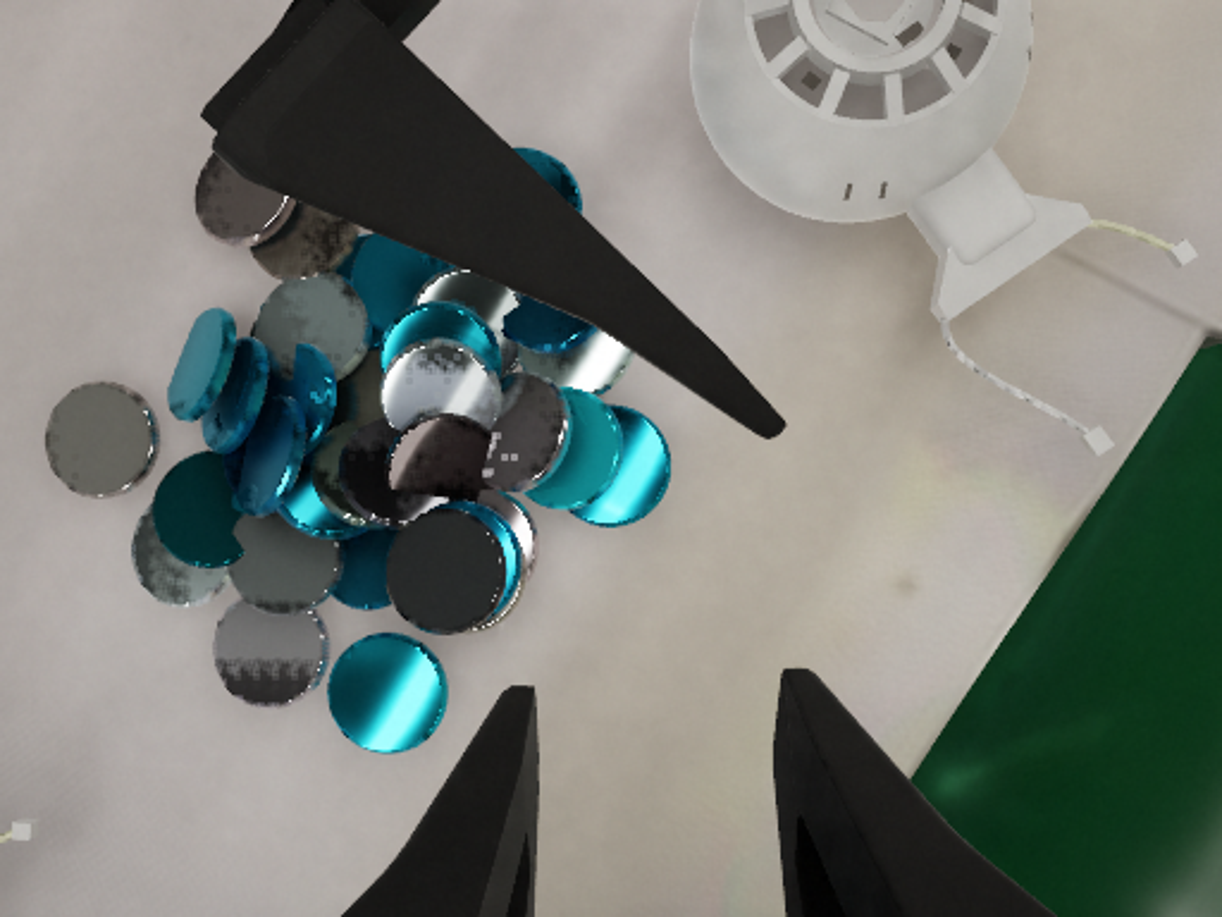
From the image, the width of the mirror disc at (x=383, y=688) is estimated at 2.7 cm.
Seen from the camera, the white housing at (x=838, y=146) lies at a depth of 19.3 cm.
